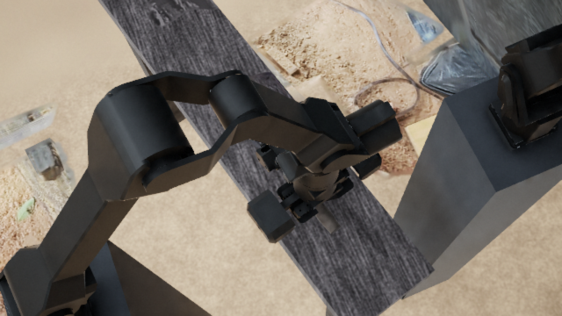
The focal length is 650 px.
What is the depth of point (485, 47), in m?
1.794
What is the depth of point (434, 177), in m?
1.036
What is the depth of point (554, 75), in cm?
67.3
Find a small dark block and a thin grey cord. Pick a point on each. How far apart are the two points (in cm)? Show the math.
Small dark block: at (41, 153), depth ≈ 190.8 cm
Thin grey cord: at (402, 71), depth ≈ 196.6 cm
Gap in the image plane ≈ 109.1 cm
Depth gap = 196.6 − 190.8 = 5.8 cm
Total distance = √(gap in the image plane² + depth gap²) = √(109.1² + 5.8²) = 109.3 cm
